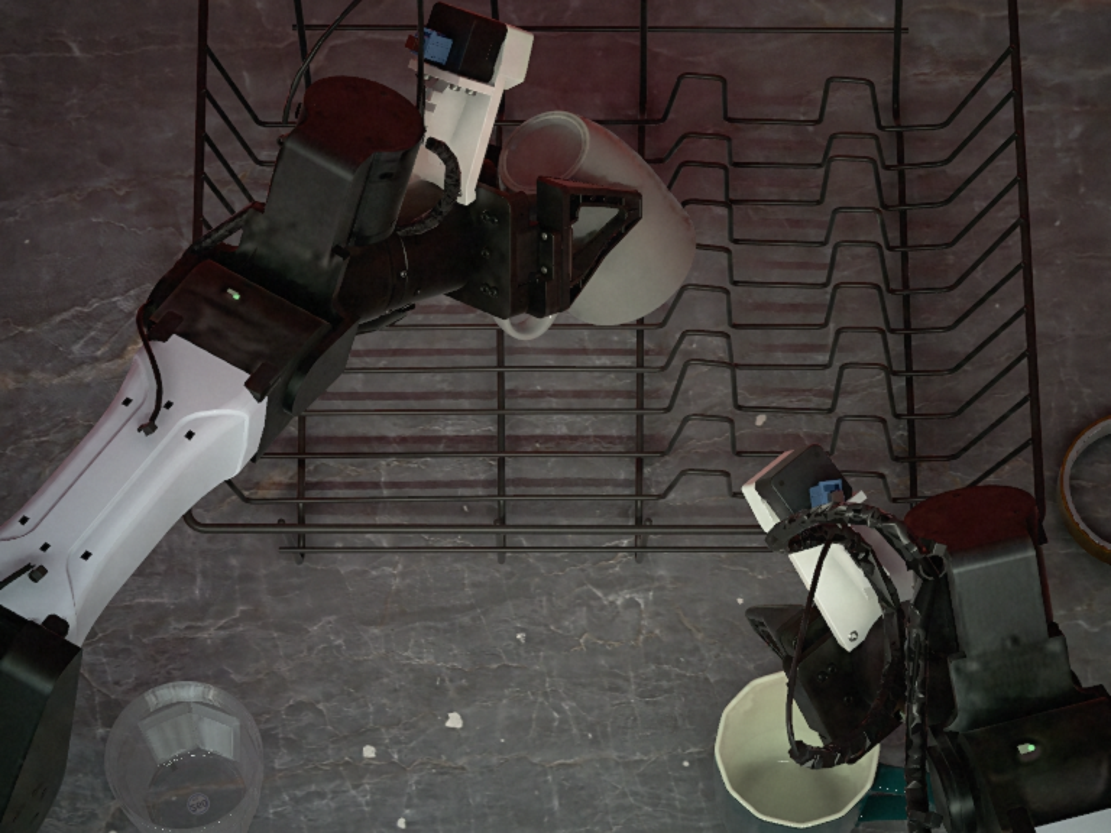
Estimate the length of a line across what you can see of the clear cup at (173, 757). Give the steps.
True size ≈ 8.3 cm
Endpoints: (104, 757), (262, 757)
Size in the image = 262 - 104 = 158 px
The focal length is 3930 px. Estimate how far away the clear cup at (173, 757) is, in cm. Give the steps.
Distance from the camera = focal length × true size / size in the image = 3930 × 8.3 / 158 = 206.4 cm
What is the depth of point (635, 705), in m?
2.117
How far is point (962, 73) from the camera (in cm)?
225.6
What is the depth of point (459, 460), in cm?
216.9
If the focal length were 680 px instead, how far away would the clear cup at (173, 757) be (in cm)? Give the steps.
Distance from the camera = focal length × true size / size in the image = 680 × 8.3 / 158 = 35.7 cm
